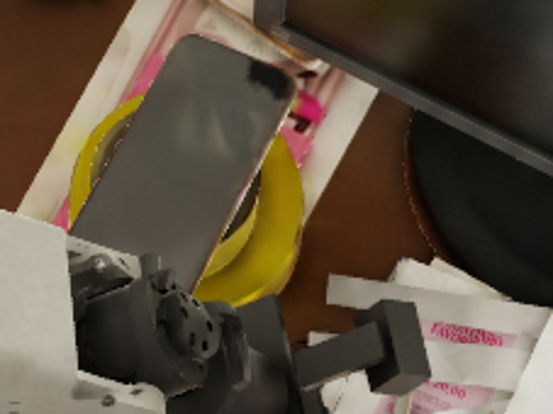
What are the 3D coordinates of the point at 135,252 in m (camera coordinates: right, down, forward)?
(-0.078, 0.025, 3.065)

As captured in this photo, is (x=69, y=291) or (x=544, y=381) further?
(x=544, y=381)

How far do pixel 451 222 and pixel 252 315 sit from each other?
0.34 metres

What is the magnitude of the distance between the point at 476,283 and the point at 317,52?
0.527 feet

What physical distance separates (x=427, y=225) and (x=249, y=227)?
12.3 cm

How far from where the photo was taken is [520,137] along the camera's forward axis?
3.11 metres

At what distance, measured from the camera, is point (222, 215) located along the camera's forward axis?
307.2 cm

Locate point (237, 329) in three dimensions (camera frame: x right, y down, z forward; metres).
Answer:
(-0.020, 0.062, 2.774)

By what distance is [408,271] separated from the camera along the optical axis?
3.15 meters

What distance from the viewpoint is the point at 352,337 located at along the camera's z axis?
2.81m

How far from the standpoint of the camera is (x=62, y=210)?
125.36 inches

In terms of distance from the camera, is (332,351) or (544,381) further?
(544,381)

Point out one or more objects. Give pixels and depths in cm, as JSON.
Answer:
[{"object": "black smartphone", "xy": [196, 110], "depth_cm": 309.2}]

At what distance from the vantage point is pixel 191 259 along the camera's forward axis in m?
3.06

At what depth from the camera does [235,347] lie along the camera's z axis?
2774 millimetres

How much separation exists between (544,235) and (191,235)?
0.741ft

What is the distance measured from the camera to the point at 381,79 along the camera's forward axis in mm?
3128
